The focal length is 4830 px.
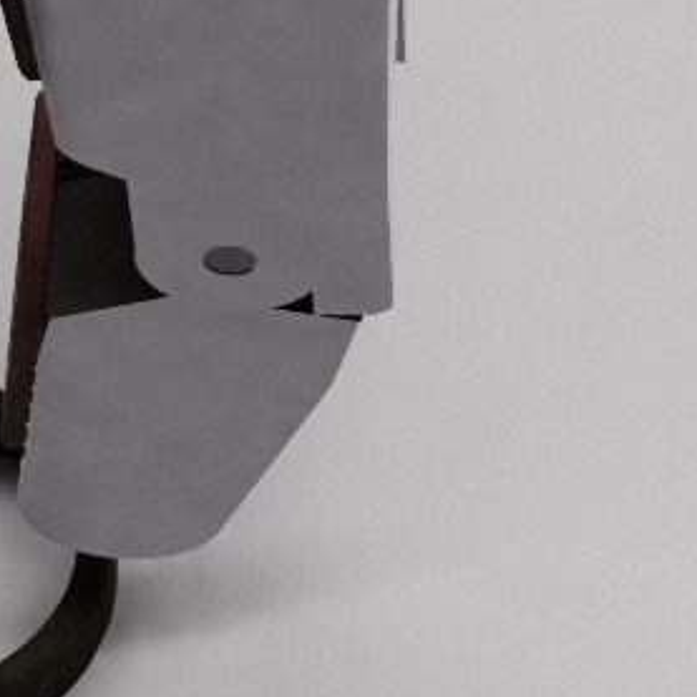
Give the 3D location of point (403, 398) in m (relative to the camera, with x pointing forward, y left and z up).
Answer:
(0.531, -0.006, -0.006)

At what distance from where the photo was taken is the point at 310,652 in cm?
50.8

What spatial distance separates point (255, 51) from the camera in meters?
0.41

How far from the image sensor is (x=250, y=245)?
43.5cm

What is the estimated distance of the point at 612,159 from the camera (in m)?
0.55

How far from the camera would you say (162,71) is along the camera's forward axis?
41.2cm

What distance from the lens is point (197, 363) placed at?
0.46 metres

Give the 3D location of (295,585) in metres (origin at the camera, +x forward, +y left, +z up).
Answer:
(0.514, 0.006, -0.025)

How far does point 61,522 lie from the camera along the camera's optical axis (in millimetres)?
483

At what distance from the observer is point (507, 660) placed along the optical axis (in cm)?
50.5

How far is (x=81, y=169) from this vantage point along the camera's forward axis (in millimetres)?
461

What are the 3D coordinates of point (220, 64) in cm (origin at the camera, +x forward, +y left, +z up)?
(41.1, 1.1, 2.4)
